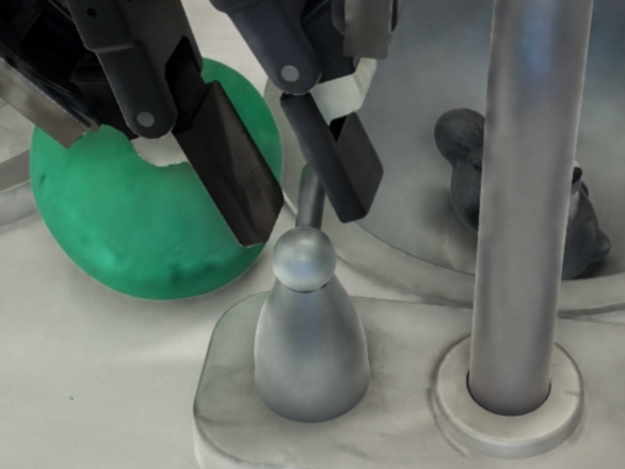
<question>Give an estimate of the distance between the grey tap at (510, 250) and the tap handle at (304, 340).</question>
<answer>6.0 cm</answer>
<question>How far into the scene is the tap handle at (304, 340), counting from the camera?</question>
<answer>38.8 cm</answer>
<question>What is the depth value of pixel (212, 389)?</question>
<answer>41.4 cm</answer>
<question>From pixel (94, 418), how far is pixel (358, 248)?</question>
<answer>8.9 cm</answer>
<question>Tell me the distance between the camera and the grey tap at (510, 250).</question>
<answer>35.5 cm</answer>
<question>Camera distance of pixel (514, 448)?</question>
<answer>39.3 cm</answer>
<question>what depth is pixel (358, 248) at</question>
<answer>46.1 cm</answer>
